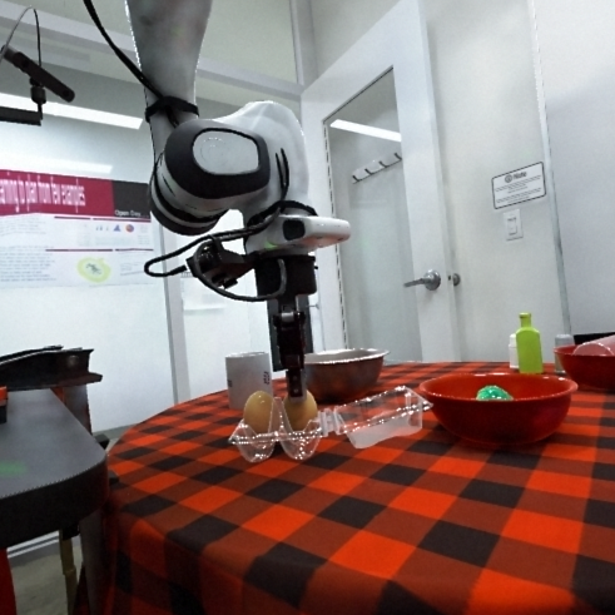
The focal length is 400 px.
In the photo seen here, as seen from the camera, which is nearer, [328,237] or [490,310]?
[328,237]

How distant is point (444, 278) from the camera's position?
1.76 m

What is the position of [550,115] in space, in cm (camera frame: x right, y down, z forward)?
(89.8, -71.5, 153.3)

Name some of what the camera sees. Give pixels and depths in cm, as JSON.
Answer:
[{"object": "green bottle", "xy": [531, 358], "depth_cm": 80.7}, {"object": "clear egg carton", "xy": [363, 432], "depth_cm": 42.6}]

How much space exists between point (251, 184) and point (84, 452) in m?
0.32

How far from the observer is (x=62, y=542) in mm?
1228

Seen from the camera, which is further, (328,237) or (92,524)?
(328,237)

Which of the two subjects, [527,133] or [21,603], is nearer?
[21,603]

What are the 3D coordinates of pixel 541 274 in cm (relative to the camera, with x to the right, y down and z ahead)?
(90.9, -13.0, 161.0)

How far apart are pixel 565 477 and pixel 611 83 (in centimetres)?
157.4

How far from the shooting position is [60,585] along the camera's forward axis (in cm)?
142.2

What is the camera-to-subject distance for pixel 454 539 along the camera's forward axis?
0.881 ft

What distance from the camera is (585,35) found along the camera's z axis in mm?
1428

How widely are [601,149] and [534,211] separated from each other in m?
0.28

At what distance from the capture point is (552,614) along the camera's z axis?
20.7cm

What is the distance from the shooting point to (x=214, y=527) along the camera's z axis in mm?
306

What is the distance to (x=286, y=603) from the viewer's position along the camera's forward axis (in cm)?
23.7

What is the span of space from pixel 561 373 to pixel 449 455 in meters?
0.50
